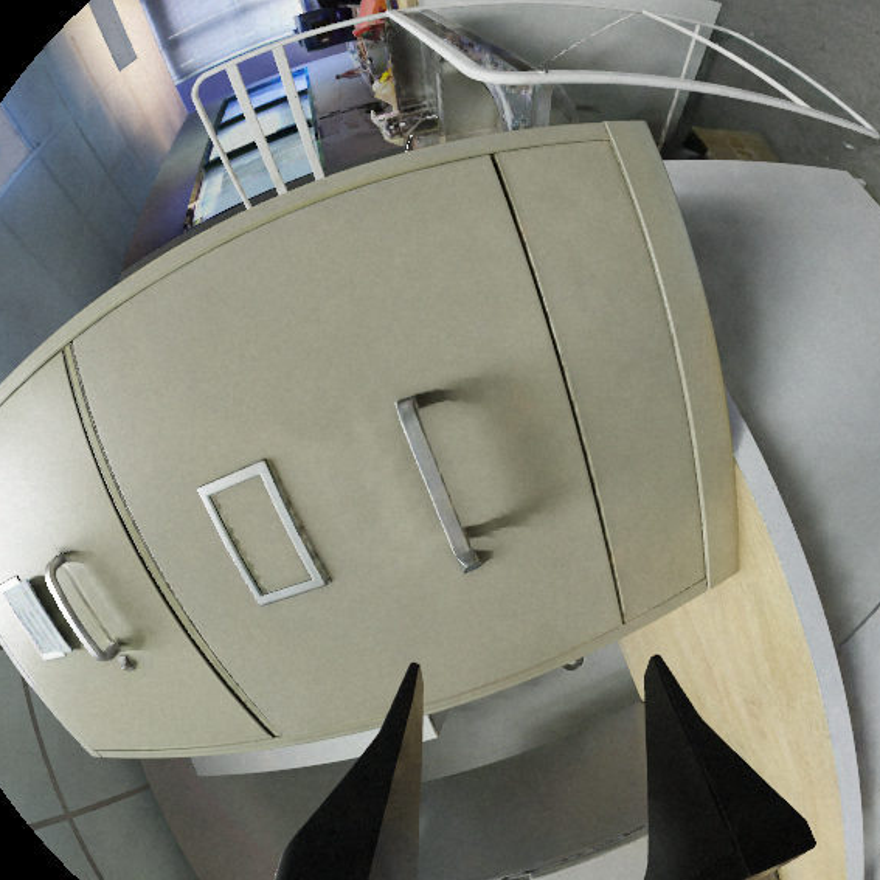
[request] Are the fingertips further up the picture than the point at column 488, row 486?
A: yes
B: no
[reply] B
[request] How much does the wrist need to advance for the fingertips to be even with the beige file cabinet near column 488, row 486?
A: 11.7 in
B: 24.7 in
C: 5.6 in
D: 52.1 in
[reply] C
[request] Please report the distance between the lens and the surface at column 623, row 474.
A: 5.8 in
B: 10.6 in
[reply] B
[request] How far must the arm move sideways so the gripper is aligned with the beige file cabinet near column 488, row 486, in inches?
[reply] Left: 0.7 in
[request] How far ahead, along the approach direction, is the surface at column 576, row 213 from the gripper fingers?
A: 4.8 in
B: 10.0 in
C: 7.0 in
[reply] C
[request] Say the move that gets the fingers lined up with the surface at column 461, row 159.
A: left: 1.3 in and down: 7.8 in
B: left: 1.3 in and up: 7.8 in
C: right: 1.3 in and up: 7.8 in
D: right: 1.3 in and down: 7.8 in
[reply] B
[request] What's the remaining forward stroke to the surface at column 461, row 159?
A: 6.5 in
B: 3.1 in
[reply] A
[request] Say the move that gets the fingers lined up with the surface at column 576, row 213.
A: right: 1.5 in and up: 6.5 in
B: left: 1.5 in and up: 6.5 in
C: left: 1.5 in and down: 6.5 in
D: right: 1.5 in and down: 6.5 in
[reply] A
